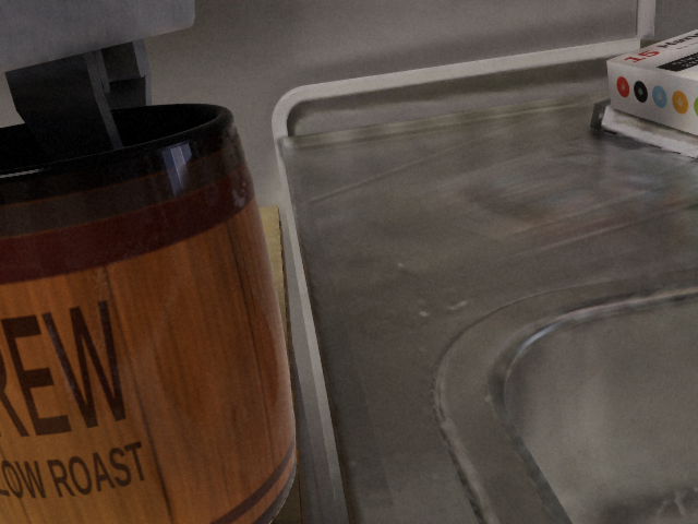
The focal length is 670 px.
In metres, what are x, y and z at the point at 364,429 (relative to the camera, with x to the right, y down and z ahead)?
(0.007, 0.073, 0.292)

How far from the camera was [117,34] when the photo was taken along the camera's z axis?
0.175 meters

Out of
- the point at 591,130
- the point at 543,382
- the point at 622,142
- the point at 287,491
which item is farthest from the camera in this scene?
the point at 591,130

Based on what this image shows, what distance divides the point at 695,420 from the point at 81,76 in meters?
0.385

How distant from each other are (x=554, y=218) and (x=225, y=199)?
0.399 metres

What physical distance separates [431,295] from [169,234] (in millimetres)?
284

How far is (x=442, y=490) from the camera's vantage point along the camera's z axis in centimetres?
25.1

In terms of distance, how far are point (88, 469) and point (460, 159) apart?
60.9cm

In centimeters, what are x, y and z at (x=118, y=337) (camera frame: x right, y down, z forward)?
(-4.8, 1.6, 14.0)

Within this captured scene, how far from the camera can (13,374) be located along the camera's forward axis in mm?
138

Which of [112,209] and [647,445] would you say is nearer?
[112,209]

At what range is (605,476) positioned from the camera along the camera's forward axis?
1.329 feet

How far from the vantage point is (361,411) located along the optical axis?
12.04 inches

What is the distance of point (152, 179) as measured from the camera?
0.453 feet

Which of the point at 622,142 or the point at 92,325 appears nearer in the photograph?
the point at 92,325

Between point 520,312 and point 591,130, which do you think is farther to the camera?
point 591,130

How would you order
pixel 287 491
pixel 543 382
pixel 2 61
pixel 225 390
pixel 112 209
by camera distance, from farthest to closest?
pixel 543 382 → pixel 287 491 → pixel 225 390 → pixel 112 209 → pixel 2 61

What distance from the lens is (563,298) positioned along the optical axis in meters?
0.379

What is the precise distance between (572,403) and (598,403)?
0.060ft

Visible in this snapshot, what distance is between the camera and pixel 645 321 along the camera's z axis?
0.375 meters

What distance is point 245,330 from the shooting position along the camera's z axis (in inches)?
6.38

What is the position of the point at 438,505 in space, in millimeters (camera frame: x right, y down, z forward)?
(33, 88, 244)

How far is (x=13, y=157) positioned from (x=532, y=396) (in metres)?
0.274
